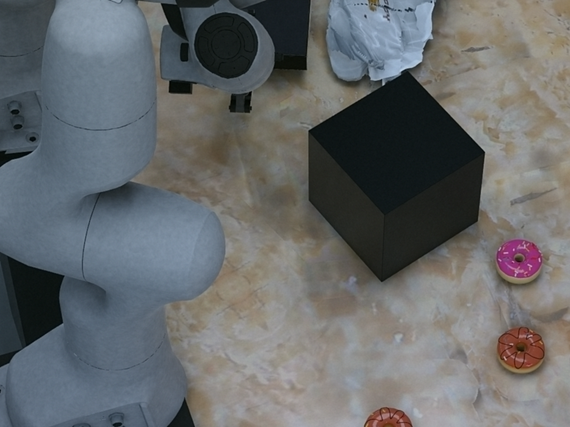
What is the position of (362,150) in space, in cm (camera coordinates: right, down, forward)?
(8.8, -7.2, 263.2)

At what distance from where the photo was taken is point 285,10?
285.4 centimetres

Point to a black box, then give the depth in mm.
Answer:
(364, 155), 2627 mm

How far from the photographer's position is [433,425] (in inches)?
102.38

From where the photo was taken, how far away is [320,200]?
2735 millimetres

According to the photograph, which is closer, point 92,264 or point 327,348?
point 92,264

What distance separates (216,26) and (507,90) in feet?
1.71

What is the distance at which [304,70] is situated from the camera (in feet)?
9.44

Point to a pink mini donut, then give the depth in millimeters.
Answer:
(527, 272), 2685 millimeters

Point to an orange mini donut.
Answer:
(521, 338)

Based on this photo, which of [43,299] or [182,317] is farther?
[43,299]

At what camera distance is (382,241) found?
2632 mm

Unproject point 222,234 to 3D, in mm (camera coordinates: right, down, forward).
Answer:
(-62, 21, 2317)

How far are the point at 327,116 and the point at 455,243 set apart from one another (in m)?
0.24

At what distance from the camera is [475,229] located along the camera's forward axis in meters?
2.74

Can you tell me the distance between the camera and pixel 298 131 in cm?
282.6

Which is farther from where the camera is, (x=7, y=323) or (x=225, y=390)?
(x=7, y=323)

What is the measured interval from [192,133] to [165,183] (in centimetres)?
8.0

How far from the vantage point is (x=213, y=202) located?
2.77 metres
